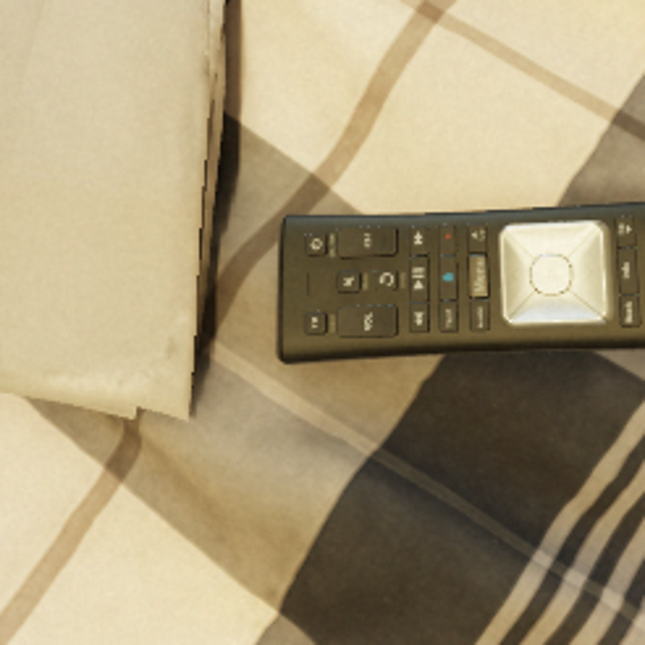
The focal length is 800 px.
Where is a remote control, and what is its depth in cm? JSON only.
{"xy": [483, 297], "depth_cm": 25.6}
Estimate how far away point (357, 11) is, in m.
0.298
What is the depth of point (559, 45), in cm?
29.5
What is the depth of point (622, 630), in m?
0.244
